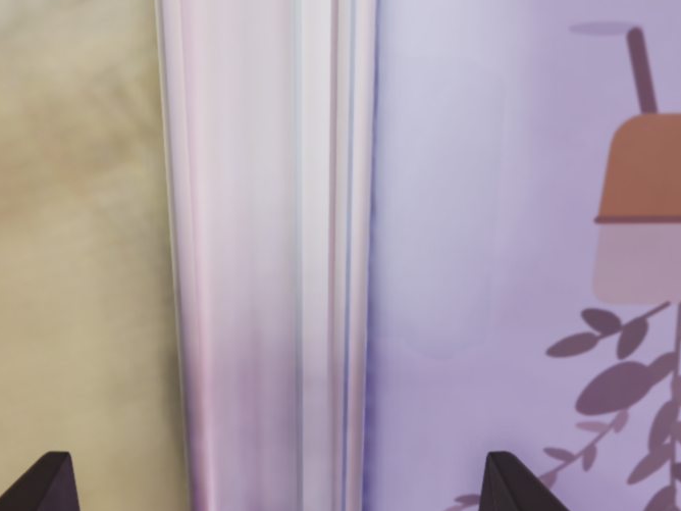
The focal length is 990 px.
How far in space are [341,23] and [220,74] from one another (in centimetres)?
1.6

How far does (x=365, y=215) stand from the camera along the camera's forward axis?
13.3cm

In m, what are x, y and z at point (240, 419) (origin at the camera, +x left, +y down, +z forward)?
(0.015, 0.024, 0.142)

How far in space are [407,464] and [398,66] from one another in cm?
6.3

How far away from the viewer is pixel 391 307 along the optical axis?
14.3cm

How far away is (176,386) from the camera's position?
160 millimetres

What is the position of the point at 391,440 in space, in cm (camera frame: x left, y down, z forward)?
(-0.8, 2.8, 15.3)

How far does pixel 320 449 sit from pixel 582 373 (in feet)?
0.133

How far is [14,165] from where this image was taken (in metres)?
0.142

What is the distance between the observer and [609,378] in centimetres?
15.0

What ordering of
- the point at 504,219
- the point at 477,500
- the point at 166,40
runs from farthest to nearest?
the point at 477,500, the point at 504,219, the point at 166,40

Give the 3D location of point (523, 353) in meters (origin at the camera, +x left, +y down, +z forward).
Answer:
(-0.027, 0.014, 0.147)

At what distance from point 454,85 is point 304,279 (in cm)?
3.3

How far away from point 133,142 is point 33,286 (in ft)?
0.095

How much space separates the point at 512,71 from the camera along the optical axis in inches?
5.07

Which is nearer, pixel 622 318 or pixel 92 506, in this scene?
pixel 622 318

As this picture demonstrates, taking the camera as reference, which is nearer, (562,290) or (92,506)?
(562,290)

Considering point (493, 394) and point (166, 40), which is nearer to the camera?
point (166, 40)

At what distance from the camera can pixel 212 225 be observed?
0.127m

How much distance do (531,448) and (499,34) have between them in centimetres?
6.5

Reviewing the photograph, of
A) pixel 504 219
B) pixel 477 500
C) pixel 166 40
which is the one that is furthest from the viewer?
pixel 477 500

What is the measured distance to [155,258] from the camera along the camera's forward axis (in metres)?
0.150

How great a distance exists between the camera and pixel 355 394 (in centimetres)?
14.5
